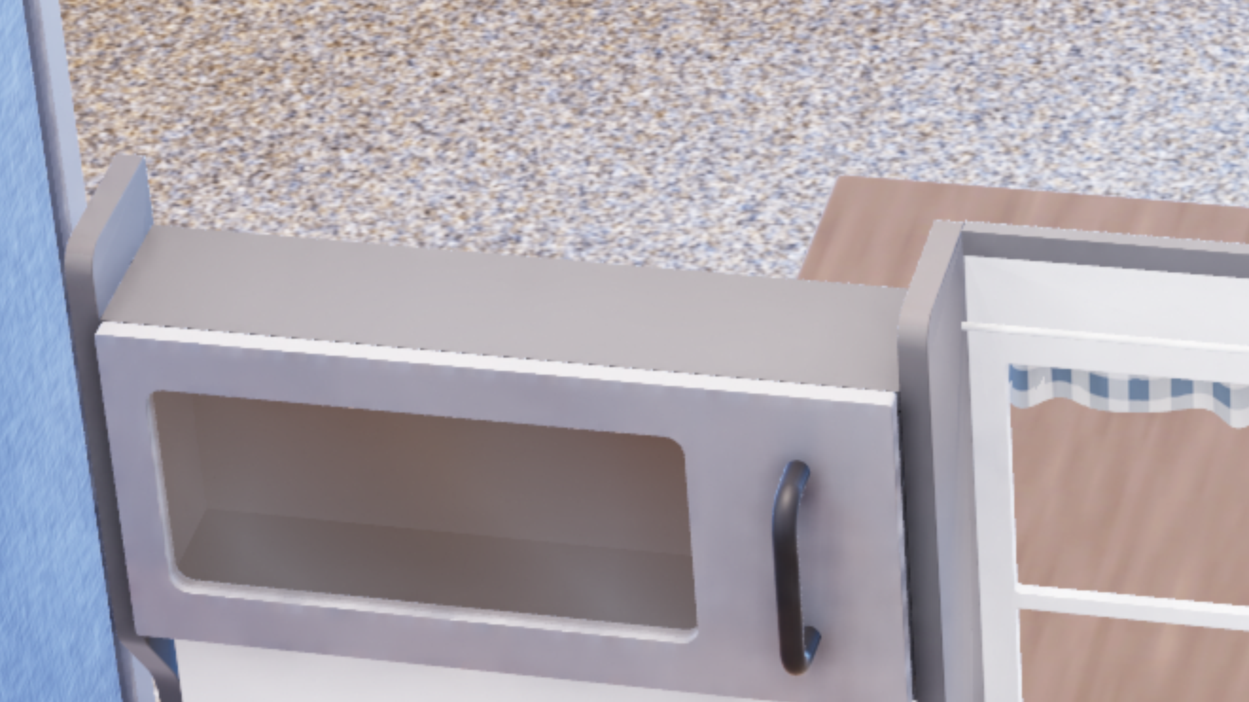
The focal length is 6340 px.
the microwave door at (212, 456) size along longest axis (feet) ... 1.1
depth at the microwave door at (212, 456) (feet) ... 8.3
